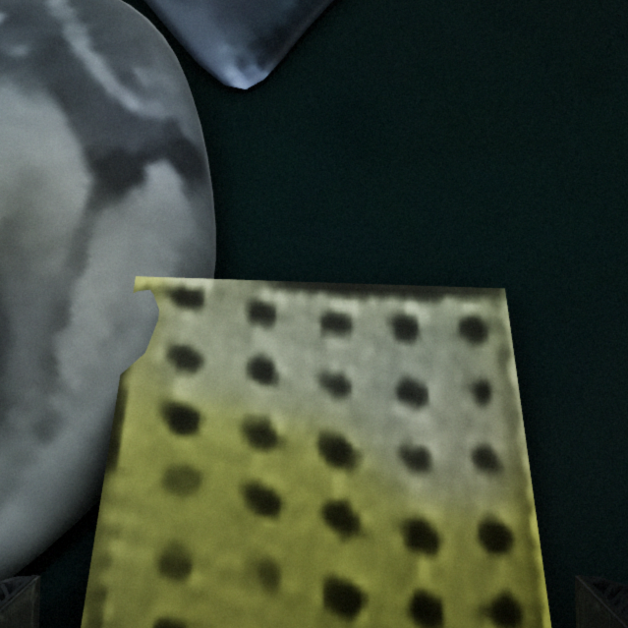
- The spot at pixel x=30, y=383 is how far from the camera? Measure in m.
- about 0.189 meters
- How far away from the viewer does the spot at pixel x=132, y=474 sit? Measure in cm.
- about 18.5 centimeters
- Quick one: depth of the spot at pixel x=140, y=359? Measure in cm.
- about 19.6 centimeters
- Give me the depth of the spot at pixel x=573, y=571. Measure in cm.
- about 20.5 centimeters
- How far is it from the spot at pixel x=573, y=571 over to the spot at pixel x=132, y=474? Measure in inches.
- about 4.3 inches
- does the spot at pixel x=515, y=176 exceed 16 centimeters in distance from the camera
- yes
